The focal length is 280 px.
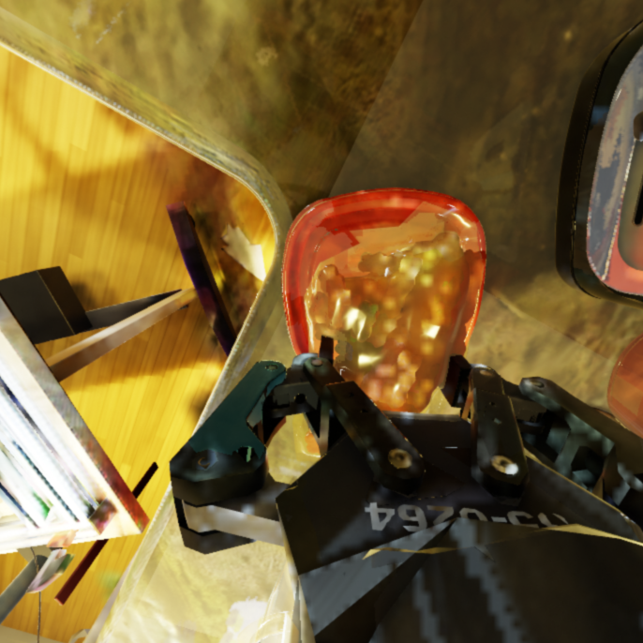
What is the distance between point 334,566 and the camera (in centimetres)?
4.6

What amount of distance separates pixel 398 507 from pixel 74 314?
1419 mm

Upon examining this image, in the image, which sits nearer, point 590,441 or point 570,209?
point 590,441

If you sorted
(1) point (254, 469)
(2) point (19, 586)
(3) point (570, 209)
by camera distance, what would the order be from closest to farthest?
(1) point (254, 469) < (3) point (570, 209) < (2) point (19, 586)

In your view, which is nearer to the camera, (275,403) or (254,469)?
(254,469)

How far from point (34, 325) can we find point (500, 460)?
4.963 ft

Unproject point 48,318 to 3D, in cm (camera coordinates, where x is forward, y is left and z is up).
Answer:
(105.6, 102.5, 0.9)

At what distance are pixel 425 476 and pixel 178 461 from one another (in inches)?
2.44

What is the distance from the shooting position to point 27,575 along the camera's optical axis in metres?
0.516

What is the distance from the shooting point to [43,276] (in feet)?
3.313

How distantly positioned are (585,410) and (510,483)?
0.197ft

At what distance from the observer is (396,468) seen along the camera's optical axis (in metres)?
0.065

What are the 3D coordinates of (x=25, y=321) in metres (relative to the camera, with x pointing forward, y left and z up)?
(1.065, 1.118, -0.005)

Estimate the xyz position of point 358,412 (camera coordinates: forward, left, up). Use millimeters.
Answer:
(83, -11, -28)

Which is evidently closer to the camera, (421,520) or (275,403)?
(421,520)

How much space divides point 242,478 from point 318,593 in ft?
0.106

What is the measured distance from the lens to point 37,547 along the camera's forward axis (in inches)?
21.12

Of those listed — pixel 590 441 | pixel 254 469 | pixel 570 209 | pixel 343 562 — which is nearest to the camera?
pixel 343 562

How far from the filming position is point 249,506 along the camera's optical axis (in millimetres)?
69

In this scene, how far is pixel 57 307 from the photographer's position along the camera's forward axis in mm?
1040

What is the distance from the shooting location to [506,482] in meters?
0.064

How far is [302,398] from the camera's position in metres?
0.121
